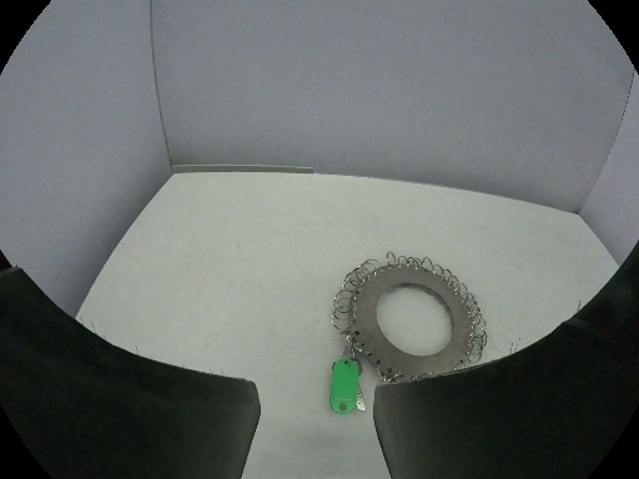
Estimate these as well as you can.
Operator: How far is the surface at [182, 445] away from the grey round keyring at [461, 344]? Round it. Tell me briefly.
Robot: About 25 cm, straight-line.
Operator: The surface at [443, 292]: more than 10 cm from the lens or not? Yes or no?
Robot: yes
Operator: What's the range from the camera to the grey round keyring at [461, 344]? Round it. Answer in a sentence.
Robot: Its depth is about 20 cm.
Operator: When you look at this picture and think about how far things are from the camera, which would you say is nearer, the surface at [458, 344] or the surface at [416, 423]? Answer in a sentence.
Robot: It's the surface at [416, 423].
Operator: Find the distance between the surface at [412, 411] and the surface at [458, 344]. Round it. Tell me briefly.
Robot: Around 21 cm, point to point.
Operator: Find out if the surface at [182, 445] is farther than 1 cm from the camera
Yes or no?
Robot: yes
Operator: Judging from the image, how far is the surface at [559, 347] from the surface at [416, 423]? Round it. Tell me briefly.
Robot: 4 cm
